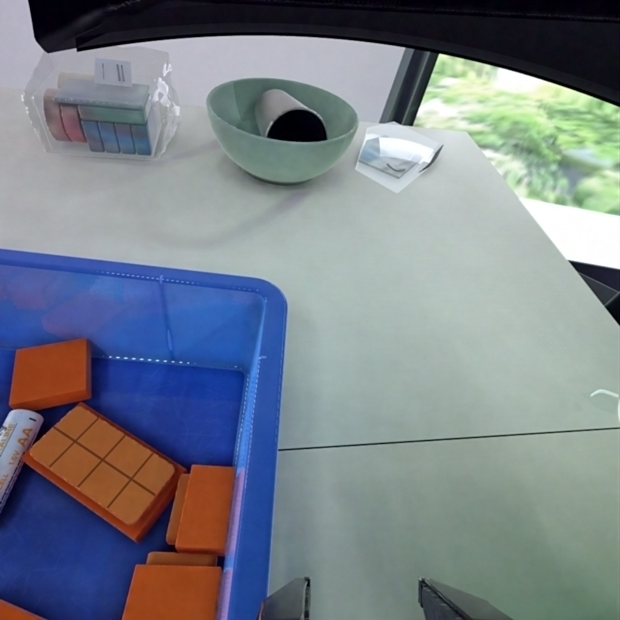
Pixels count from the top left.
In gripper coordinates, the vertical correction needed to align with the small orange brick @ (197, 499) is 14 mm down.
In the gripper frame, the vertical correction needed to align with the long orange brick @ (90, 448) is 4 mm up.
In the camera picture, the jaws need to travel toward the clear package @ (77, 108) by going up.
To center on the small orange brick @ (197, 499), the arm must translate left.
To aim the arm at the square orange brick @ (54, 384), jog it 135 mm to the left and 30 mm up.
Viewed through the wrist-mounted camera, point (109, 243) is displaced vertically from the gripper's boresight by 117 mm up.
